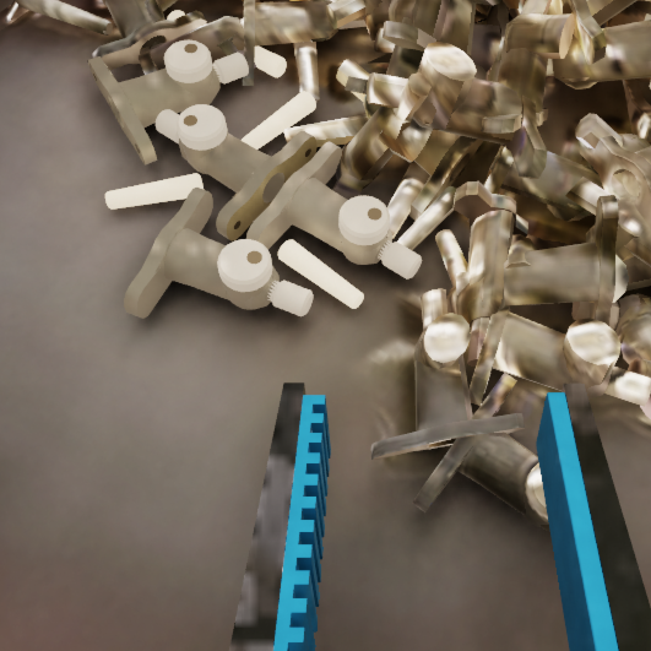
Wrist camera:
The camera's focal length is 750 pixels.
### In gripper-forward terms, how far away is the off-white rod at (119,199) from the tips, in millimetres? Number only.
83

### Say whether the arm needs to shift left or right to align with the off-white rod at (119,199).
left

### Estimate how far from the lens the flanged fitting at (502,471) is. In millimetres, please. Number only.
168

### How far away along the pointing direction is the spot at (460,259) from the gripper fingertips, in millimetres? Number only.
68

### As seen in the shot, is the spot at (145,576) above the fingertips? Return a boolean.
false

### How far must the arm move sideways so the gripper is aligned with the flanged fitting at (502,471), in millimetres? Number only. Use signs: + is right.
+17

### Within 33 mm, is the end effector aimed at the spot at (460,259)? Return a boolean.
true

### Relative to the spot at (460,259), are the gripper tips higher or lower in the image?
lower

